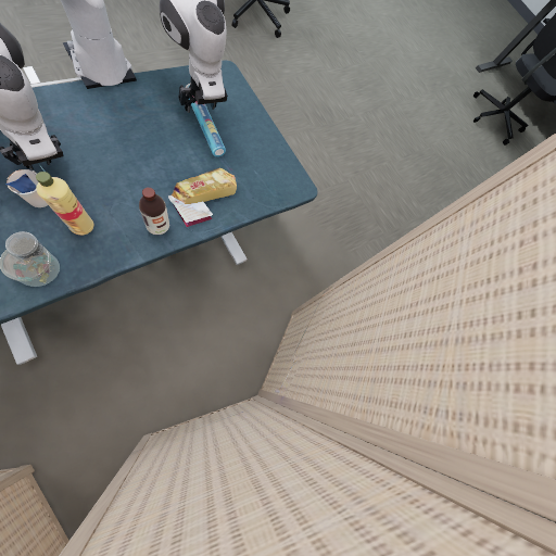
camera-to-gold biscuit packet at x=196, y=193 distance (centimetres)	91
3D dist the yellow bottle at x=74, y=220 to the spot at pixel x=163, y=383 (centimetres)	95
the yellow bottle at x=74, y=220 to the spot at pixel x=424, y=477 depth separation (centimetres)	41
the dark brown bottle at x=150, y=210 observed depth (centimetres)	76
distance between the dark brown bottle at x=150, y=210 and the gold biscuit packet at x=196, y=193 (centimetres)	19
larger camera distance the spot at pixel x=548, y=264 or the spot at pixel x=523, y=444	spot at pixel x=548, y=264
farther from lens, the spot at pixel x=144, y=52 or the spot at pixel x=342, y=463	spot at pixel x=144, y=52
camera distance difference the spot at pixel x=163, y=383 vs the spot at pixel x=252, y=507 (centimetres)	103
